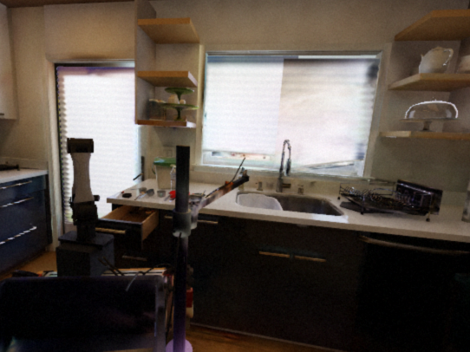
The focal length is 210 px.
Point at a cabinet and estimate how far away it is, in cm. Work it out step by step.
Pixel: (244, 301)
Endpoints: (221, 285), (286, 292)
Size in the image = √((286 − 221)² + (292 − 285)²) = 65 px
Real size ≈ 39.8 cm
Distance = focal length × real size ÷ size in the image = 210 × 39.8 ÷ 65 = 128.6 cm
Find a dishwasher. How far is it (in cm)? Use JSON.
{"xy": [396, 279], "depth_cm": 116.7}
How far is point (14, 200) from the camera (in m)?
1.844
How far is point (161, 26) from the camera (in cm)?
150.2
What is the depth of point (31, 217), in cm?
201.5
